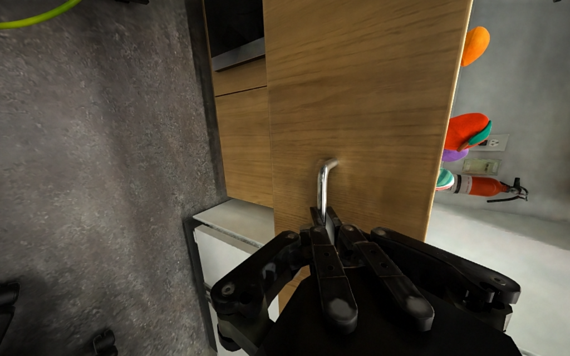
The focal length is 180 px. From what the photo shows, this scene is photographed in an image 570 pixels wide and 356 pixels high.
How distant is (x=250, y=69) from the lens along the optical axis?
629 millimetres

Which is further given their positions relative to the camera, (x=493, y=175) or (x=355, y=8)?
(x=493, y=175)

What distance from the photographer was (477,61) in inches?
28.80

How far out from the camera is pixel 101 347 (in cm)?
59.5

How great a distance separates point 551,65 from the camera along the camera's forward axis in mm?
639

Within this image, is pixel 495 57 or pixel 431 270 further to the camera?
pixel 495 57

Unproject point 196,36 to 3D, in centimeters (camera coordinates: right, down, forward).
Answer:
(-38.7, -62.2, 78.2)

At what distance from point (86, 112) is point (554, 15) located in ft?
5.170

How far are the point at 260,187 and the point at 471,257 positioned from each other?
0.712 m

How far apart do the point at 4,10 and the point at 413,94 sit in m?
0.870

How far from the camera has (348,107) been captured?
14.8 centimetres

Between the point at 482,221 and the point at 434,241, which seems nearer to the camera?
the point at 434,241

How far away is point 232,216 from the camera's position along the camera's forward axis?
827 millimetres

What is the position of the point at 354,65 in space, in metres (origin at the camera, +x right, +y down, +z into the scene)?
(0.054, -0.087, 0.138)

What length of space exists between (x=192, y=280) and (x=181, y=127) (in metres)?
0.751

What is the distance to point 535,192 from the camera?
729 mm

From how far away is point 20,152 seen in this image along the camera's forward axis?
1.501 ft
